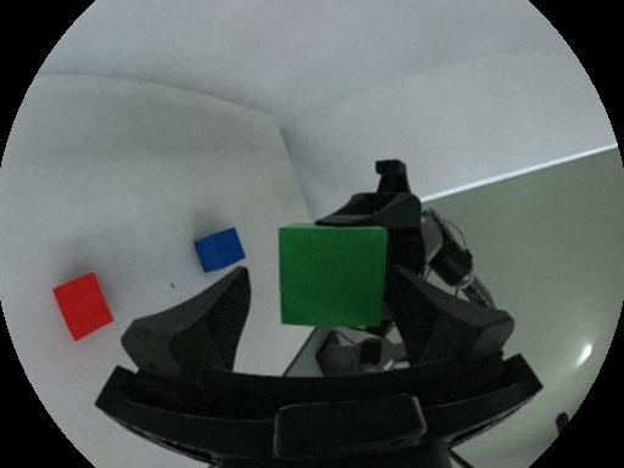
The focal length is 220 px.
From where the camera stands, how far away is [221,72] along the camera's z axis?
319 mm

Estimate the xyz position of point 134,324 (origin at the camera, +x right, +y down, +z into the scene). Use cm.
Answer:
(-5.1, 2.6, 4.5)

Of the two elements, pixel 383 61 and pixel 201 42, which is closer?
pixel 201 42

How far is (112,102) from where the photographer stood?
185mm

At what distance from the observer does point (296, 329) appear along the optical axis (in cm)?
45.8

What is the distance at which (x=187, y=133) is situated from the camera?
315mm

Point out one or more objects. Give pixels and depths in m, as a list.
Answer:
- red cube (94, 311): 0.118 m
- green cube (327, 296): 0.100 m
- blue cube (224, 249): 0.285 m

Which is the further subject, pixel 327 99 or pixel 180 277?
pixel 327 99

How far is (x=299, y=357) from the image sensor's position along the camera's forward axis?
1.471 feet

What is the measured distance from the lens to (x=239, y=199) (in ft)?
1.33

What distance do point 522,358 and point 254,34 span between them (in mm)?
462

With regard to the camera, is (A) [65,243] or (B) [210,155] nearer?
(A) [65,243]

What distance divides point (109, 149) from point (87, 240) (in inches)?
4.93

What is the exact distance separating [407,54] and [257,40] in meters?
0.39

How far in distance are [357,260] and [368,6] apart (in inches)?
17.11

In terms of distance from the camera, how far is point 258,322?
0.37m

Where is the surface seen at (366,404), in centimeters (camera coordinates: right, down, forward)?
(0.7, 2.2, 2.2)

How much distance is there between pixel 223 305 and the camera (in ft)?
0.26
